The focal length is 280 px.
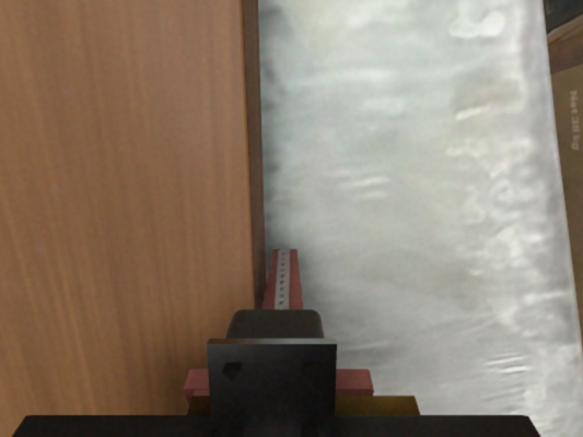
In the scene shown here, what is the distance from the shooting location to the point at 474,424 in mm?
75

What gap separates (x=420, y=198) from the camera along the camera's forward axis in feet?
0.513

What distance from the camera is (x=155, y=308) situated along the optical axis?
0.118 m

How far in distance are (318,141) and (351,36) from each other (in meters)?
0.052

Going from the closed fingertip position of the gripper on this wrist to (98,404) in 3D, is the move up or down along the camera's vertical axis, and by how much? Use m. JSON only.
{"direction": "down", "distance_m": 0.061}

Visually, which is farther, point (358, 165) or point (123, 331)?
point (358, 165)

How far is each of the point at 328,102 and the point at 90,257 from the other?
0.128 metres

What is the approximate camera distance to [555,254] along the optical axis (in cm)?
16.4

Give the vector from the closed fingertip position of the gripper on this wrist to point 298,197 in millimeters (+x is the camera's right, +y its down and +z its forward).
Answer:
(7, -37, -1)

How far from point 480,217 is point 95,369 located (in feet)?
0.682

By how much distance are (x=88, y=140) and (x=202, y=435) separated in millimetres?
102

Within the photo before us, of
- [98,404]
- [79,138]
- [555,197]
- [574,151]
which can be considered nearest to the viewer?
[79,138]

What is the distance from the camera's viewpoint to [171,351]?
12.3 centimetres

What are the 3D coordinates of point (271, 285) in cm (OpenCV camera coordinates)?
(-0.9, 3.1, 13.2)

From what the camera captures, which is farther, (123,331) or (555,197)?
(555,197)

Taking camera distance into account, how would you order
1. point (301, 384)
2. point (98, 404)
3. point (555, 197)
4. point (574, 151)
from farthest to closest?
point (574, 151), point (555, 197), point (98, 404), point (301, 384)

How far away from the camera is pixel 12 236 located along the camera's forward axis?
111mm

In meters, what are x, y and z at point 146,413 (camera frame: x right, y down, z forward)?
(-0.068, 0.091, 0.132)

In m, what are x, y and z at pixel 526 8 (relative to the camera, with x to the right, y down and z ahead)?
(0.112, -0.100, 0.134)

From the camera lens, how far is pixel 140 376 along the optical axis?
0.415 feet

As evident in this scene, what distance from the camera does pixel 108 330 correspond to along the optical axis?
121 millimetres

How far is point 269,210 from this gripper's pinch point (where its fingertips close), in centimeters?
3.1

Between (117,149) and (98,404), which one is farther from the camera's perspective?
(98,404)

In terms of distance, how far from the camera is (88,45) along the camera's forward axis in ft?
0.310

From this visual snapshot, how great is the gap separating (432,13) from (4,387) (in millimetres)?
263

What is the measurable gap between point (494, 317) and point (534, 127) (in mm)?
112

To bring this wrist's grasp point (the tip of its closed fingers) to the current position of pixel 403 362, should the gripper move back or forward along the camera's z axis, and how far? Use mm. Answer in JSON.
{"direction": "forward", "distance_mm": 25}
